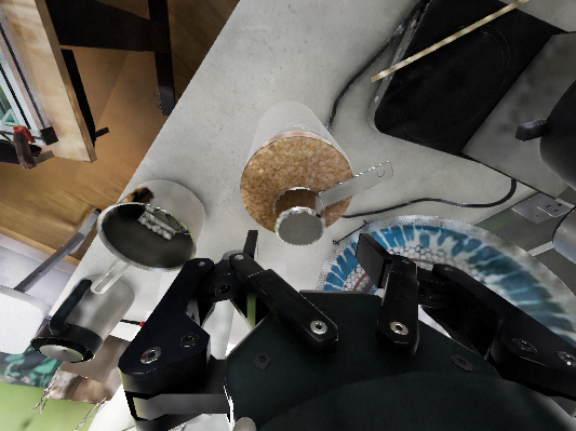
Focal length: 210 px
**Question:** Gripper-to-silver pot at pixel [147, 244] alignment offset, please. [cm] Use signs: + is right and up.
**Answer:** -30.3, -14.6

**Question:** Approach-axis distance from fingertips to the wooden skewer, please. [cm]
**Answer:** 17.3

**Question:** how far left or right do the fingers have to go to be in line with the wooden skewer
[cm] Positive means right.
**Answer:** 21.4

